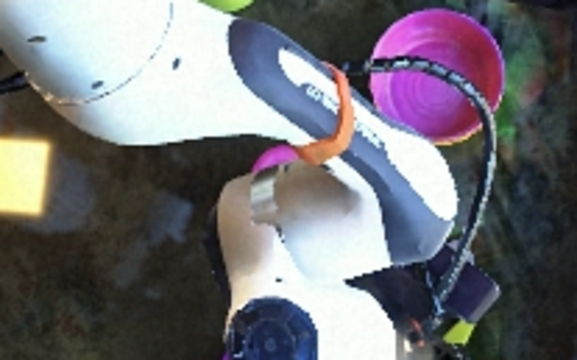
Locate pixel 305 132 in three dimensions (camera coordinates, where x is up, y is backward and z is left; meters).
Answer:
(0.032, -1.412, -0.011)

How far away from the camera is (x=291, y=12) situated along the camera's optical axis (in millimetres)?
1926

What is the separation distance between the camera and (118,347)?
6.143 ft

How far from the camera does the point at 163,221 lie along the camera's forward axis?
1.893 m

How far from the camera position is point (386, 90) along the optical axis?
188.7cm

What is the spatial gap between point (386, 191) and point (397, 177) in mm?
13

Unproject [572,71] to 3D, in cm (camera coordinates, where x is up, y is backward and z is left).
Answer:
(9.9, -190.3, -25.8)

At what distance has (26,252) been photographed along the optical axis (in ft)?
6.212

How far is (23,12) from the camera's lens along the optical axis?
1286mm

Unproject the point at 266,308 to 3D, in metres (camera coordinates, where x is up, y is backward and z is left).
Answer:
(-0.089, -1.474, 0.015)

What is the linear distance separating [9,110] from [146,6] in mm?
620

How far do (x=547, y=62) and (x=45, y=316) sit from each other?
504 mm

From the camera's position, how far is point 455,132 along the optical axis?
6.153ft

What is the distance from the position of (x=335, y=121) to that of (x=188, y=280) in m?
0.493

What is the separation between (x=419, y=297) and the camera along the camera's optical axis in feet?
5.276

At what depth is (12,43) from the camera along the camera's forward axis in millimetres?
1313
